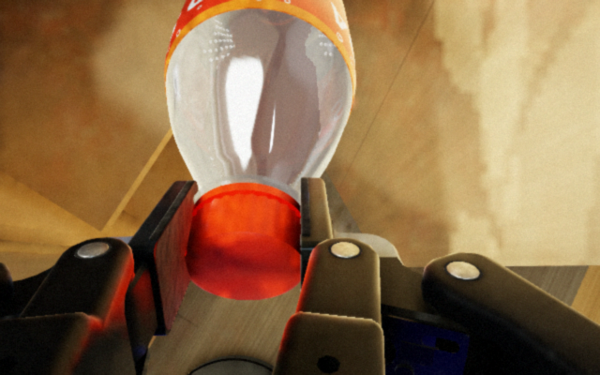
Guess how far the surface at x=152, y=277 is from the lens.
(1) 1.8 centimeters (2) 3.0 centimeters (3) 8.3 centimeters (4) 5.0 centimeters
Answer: (3) 8.3 centimeters
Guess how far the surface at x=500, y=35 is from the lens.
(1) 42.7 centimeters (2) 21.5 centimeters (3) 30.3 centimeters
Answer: (2) 21.5 centimeters
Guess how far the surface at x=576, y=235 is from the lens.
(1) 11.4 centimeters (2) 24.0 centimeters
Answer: (2) 24.0 centimeters
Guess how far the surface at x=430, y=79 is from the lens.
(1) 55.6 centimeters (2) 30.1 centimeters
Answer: (2) 30.1 centimeters
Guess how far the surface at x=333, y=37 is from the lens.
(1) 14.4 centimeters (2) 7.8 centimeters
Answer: (1) 14.4 centimeters
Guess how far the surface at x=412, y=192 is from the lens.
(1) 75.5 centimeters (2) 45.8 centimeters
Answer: (2) 45.8 centimeters
